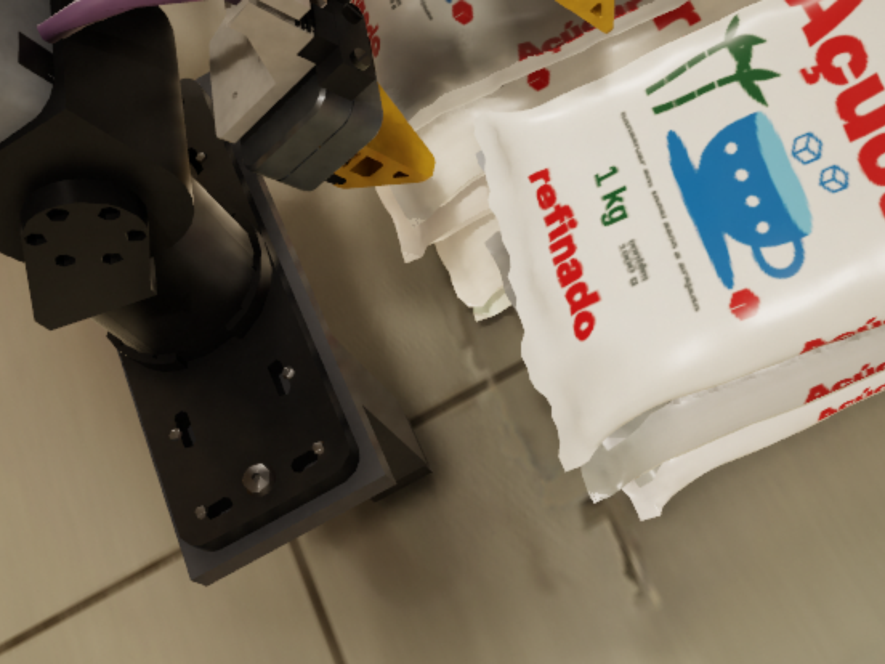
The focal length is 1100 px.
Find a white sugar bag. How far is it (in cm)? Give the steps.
Location: (768, 119)
Edges: (728, 16), (856, 333)
Apparent size = sqrt((856 - 728)^2 + (333 - 16)^2) = 342 px
Real size: about 14.1 cm
Distance from the camera = focal length * real size / apparent size = 1100 * 14.1 / 342 = 45.4 cm
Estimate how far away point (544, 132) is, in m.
0.47
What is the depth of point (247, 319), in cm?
41.1
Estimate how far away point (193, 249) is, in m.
0.38
